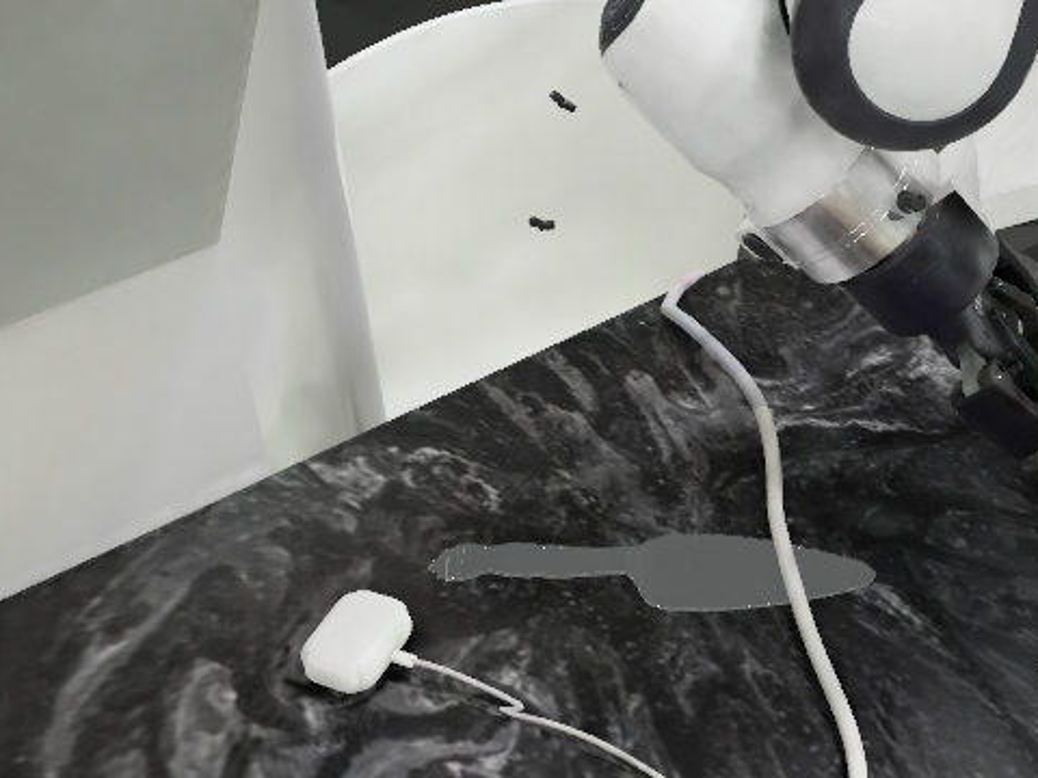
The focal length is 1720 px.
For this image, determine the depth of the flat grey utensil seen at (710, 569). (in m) 0.927m
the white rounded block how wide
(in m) 0.059m
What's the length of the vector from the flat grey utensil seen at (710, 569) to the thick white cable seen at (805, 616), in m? 0.065m
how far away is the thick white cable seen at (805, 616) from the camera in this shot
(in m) 0.885m
